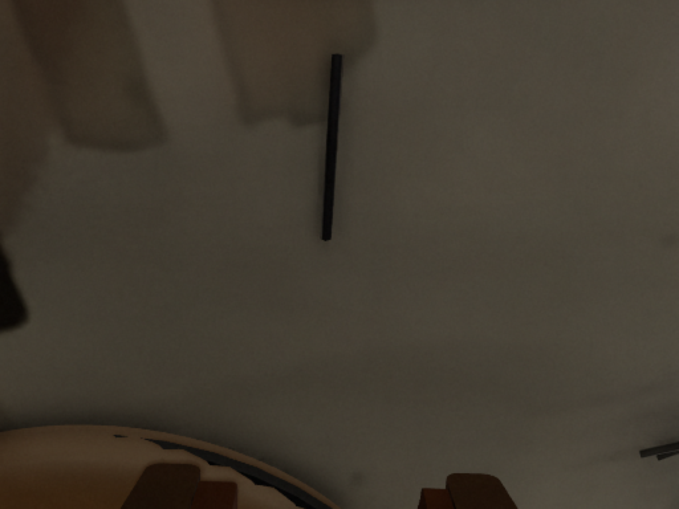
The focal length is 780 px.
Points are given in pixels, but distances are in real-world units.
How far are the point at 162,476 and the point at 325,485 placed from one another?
0.09 m

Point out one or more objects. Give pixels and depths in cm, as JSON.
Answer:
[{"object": "thin black rod", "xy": [325, 231], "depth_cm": 12.3}]

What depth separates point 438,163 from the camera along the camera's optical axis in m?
0.12

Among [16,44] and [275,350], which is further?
[275,350]

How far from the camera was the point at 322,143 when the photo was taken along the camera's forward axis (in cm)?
11.9

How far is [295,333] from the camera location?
13.3cm

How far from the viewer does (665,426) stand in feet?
0.47

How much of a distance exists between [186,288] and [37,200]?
0.088 feet

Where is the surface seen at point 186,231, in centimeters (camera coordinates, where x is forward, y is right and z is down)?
(12.5, -2.5, -0.4)

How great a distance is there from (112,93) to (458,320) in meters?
0.07

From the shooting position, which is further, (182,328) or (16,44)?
(182,328)

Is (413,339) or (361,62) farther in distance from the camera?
(413,339)

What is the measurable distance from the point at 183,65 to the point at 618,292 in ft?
0.26

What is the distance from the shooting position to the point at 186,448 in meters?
0.14

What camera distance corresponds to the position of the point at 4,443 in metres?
0.14

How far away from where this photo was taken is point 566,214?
125mm

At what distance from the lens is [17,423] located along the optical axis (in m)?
0.14

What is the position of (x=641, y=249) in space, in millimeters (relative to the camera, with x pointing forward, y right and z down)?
(127, 49, -1)
